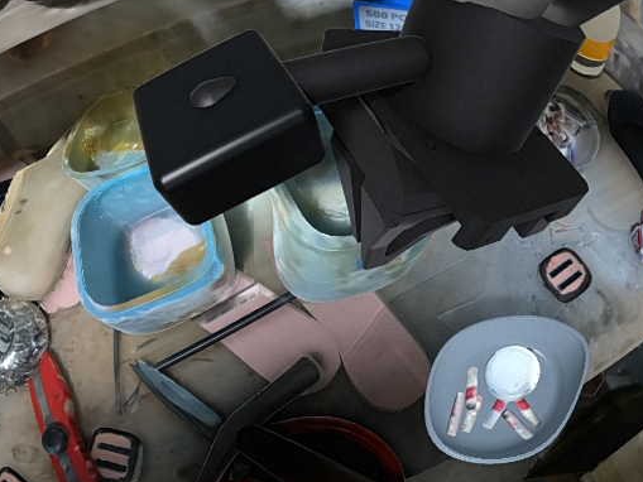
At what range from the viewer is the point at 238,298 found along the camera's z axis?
1.096 feet

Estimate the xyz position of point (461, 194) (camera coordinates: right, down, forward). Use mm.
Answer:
(39, -12, 122)

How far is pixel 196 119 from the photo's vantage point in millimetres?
103

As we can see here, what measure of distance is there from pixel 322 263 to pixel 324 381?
0.389ft

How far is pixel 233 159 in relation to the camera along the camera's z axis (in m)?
0.100

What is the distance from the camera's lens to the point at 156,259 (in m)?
0.351

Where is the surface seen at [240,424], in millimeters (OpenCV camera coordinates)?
(-48, 114, 262)

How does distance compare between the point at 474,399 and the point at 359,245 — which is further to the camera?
the point at 474,399

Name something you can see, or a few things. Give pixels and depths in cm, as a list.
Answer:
- thin black rod [249,319]: 31.6 cm
- white cap [502,381]: 27.6 cm
- blue tub [119,241]: 35.8 cm

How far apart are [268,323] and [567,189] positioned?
23.4 cm

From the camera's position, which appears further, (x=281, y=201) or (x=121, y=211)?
(x=121, y=211)

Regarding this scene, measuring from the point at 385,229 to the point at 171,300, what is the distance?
0.162m

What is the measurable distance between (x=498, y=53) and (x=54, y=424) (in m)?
0.347

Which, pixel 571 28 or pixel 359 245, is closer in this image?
pixel 571 28

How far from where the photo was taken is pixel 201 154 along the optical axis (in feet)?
0.321

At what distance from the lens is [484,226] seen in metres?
0.119

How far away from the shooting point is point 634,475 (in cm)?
46.0

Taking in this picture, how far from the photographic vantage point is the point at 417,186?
147 millimetres
